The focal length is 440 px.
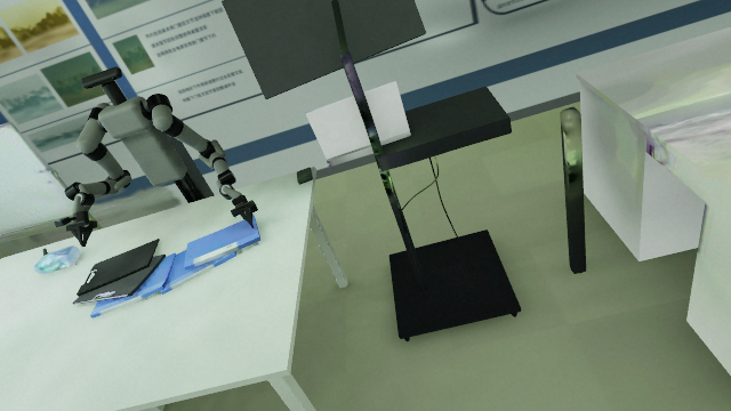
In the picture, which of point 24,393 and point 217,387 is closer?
point 217,387

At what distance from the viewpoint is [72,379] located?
1.479 metres

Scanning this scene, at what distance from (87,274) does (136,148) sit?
610mm

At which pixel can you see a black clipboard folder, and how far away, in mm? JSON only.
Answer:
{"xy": [105, 270], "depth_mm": 1957}

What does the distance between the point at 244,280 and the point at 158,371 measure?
398 mm

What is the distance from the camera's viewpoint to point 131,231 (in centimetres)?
222.1

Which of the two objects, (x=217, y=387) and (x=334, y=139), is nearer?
(x=217, y=387)

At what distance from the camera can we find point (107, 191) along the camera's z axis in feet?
6.733

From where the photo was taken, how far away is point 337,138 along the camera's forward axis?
1.795 meters

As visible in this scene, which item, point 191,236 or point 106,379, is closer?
point 106,379

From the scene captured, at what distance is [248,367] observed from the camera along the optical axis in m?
1.291

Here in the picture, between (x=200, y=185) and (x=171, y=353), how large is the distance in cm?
108.8

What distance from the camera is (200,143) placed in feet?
6.681

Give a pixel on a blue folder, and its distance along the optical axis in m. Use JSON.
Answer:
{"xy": [209, 247], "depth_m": 1.813}

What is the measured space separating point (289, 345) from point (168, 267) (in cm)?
79.4

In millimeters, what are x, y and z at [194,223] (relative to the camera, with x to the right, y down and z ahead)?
(-803, 83, 2087)

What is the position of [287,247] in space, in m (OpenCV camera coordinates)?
(-0.301, 0.160, 1.707)

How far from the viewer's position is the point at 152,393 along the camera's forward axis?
1.323m

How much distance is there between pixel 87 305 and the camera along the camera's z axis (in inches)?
71.20
